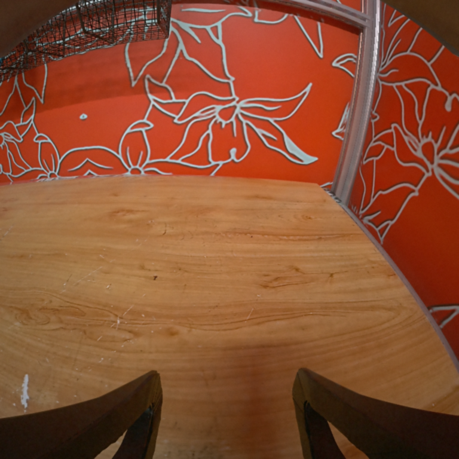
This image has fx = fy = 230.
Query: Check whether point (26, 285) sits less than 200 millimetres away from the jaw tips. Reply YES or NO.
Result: NO
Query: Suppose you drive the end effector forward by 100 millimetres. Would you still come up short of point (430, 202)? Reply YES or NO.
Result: YES
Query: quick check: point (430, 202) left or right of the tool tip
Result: right
